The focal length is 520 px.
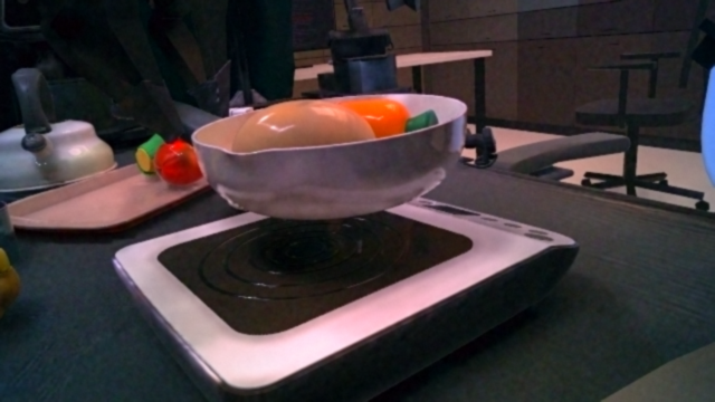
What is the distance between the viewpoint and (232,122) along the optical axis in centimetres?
25.4

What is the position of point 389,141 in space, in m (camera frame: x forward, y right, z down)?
(0.175, 0.011, -0.020)

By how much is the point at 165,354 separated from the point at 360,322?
10.3 centimetres

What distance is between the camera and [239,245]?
0.25 m

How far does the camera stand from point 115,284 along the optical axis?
0.993 ft

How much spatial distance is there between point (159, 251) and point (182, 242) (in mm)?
13

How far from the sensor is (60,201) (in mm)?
484

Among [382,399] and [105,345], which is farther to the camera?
[105,345]

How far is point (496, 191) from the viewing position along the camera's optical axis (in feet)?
1.34

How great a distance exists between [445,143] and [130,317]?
18.0 cm

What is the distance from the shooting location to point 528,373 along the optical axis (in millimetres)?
192

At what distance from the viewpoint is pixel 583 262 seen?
0.28 metres

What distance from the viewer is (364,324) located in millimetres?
171

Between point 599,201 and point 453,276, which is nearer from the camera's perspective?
point 453,276

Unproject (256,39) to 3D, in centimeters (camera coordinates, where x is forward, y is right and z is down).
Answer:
(106.3, -20.6, -32.8)

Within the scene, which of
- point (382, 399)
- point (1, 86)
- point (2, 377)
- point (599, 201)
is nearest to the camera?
point (382, 399)

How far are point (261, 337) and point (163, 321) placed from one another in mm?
43

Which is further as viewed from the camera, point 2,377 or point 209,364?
point 2,377

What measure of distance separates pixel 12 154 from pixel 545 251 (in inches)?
19.92

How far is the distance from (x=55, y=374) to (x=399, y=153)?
172 mm

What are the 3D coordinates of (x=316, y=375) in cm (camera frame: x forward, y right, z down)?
(15.2, -1.2, 5.1)

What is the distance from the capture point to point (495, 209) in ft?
1.21

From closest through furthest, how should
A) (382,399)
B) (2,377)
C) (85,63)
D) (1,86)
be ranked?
(382,399)
(2,377)
(85,63)
(1,86)
